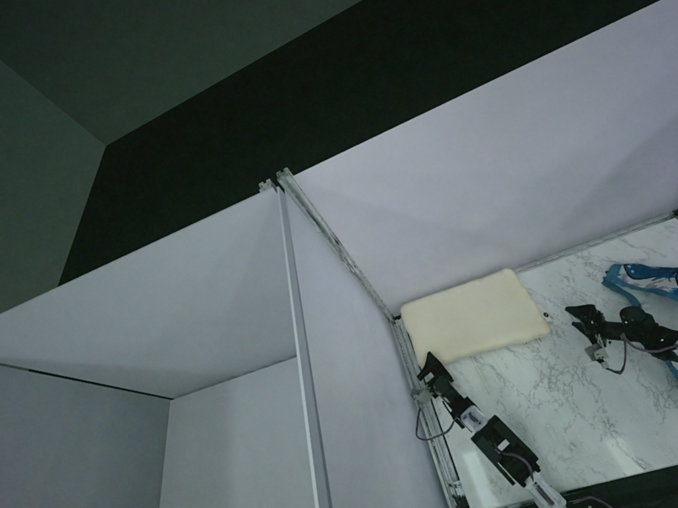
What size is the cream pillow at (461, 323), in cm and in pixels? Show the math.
True size ≈ 47.8 cm
Edges: (411, 342), (532, 299)
Size in pixels = √((532 − 411)² + (342 − 299)²) = 128 px
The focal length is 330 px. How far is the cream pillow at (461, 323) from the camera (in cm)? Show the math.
Distance from the camera = focal length × true size ÷ size in pixels = 330 × 47.8 ÷ 128 = 123.2 cm
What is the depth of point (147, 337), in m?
1.206
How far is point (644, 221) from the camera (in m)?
1.319
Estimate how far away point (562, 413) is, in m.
1.107
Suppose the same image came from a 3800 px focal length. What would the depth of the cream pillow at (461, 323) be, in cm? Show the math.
Distance from the camera = focal length × true size ÷ size in pixels = 3800 × 47.8 ÷ 128 = 1419.1 cm
